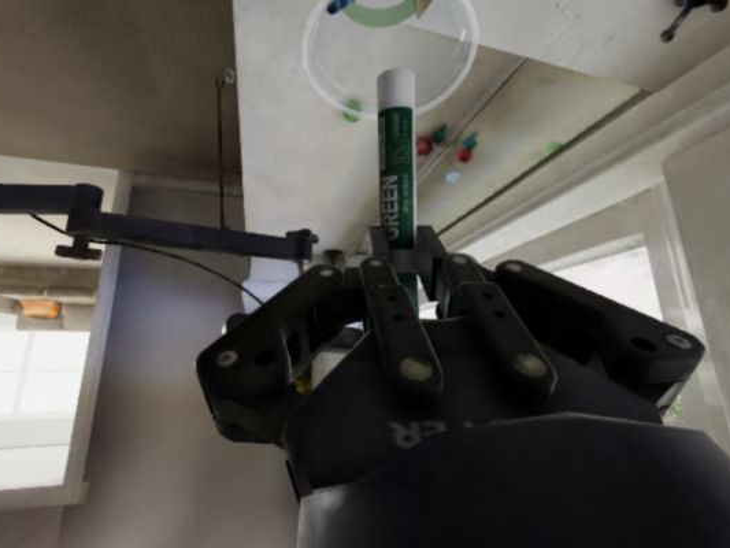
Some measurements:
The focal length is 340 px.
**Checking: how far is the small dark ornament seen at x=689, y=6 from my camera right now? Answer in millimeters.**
Around 262 mm.

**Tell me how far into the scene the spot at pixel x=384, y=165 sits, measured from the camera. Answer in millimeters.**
Around 158 mm.

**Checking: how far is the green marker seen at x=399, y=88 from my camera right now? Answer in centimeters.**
Around 15.2 cm.

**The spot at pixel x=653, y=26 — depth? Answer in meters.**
Around 0.297 m.

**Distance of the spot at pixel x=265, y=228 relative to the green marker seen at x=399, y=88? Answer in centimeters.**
Around 118.2 cm.

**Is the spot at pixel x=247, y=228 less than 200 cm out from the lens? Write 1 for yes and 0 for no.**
1

